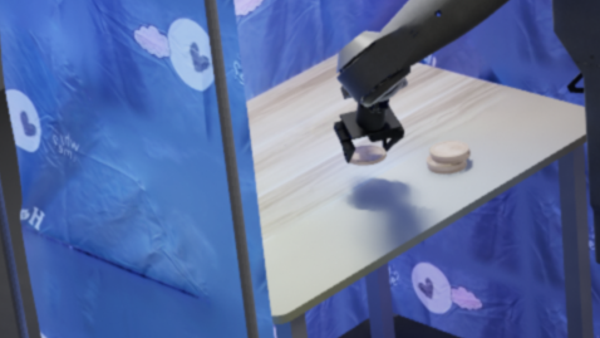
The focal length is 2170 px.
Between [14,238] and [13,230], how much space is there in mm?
47

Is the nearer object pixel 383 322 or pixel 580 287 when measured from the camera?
pixel 580 287

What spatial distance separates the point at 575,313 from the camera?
4.686m

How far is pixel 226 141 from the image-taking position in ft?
11.947

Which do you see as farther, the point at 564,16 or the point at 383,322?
the point at 383,322

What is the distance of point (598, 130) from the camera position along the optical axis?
12.963ft

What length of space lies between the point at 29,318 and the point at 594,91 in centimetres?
205.5

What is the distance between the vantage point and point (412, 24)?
3589 millimetres

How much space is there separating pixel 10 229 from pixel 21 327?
1531 mm

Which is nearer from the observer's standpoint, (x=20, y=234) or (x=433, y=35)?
(x=433, y=35)

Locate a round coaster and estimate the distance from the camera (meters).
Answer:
(452, 152), 4.315 meters

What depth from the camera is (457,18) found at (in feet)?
11.761

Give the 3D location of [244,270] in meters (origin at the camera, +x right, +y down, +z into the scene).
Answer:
(-0.096, 0.175, 3.747)

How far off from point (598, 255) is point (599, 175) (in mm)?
178

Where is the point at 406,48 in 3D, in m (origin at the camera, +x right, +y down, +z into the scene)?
(0.176, -0.200, 3.598)

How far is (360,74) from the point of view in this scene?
11.888 feet

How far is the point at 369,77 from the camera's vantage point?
3.620m

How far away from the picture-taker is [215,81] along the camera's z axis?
11.808 feet
